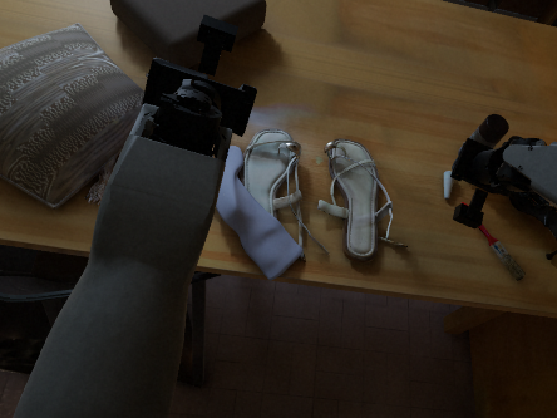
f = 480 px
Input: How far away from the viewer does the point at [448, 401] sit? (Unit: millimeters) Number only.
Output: 1534
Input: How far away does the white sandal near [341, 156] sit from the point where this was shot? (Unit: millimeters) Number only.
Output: 901
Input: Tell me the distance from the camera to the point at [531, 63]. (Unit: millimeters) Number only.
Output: 1144
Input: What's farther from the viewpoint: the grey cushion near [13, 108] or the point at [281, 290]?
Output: point at [281, 290]
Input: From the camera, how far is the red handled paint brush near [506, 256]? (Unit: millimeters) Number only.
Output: 887
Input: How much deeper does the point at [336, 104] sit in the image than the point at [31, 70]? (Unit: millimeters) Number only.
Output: 172
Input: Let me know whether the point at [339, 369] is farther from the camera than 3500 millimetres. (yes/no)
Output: No
